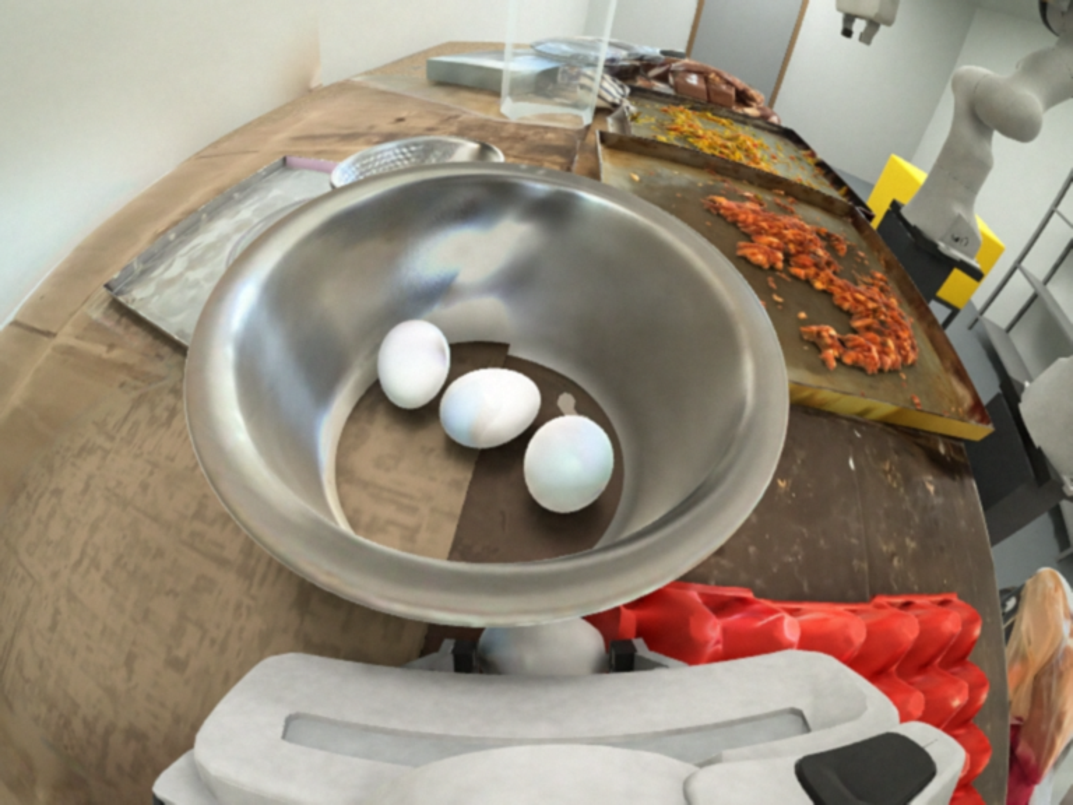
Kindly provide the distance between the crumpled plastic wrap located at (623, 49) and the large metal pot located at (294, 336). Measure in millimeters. 1176 millimeters
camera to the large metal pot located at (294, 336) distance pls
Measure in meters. 0.211 meters
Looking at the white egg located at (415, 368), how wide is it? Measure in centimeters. 4.4 centimeters
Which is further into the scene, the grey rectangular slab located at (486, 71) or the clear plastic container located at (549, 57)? the grey rectangular slab
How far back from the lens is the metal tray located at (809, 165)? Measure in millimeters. 765 millimeters
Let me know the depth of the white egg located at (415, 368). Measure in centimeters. 25.7 centimeters
